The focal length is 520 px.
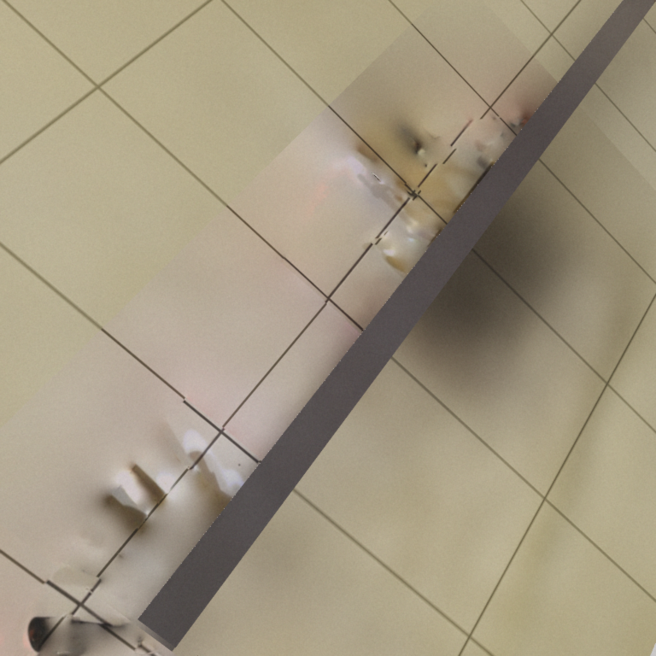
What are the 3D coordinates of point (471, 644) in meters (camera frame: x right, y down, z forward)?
(0.289, 0.635, 1.044)

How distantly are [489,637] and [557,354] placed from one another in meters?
0.629

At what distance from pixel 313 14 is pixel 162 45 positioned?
0.348m

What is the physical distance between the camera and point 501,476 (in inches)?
44.42

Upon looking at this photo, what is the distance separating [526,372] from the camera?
1193 mm

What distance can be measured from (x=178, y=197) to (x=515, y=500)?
93.9cm

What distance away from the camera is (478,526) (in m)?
1.091

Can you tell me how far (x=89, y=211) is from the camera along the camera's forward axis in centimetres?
93.2

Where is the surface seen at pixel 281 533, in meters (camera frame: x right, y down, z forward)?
(-0.085, 0.377, 0.955)

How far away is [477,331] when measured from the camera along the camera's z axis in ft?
3.824

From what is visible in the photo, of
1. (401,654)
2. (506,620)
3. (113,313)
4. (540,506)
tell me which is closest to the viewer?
(113,313)

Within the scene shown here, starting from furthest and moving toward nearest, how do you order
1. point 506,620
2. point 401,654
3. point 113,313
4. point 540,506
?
point 540,506, point 506,620, point 401,654, point 113,313

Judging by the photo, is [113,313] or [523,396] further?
[523,396]

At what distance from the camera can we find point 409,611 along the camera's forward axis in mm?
1012

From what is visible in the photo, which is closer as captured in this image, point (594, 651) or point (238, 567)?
point (238, 567)

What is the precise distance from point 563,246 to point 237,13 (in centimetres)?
92.0

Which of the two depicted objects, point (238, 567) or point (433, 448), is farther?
point (433, 448)

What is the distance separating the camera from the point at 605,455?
1.230 meters

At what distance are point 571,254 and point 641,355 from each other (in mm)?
319

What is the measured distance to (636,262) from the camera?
4.478ft

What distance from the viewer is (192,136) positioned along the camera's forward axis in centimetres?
101.7

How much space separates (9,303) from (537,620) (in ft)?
3.934

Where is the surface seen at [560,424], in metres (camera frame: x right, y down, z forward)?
(0.537, 0.222, 1.202)
